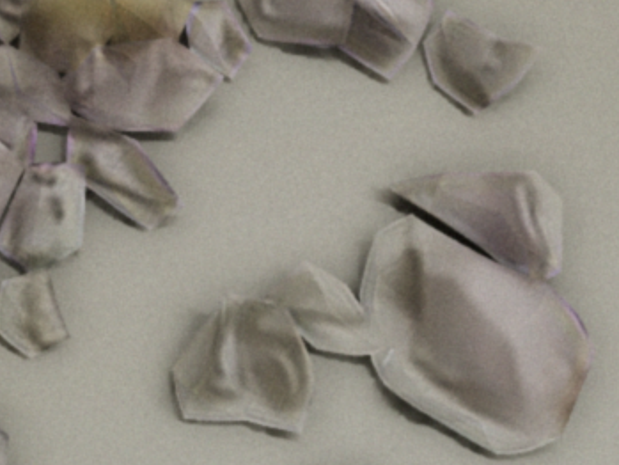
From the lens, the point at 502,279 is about 30.9cm away.
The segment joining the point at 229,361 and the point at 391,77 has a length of 8.4cm.
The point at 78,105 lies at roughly 30.0cm from the camera.
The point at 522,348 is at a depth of 30.3cm.
